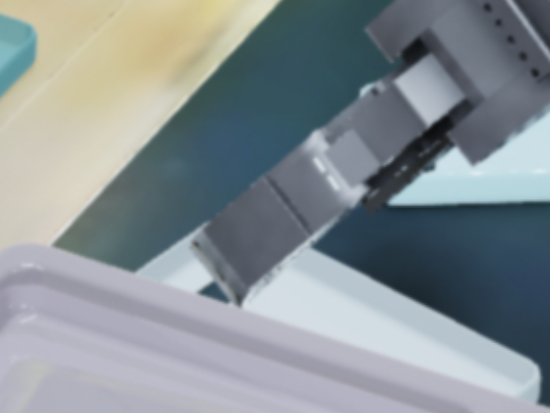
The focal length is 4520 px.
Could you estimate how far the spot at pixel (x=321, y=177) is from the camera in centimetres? 140 centimetres.
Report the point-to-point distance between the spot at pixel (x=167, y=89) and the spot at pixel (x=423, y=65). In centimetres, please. 28 centimetres.
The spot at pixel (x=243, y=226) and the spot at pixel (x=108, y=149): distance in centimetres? 20 centimetres.
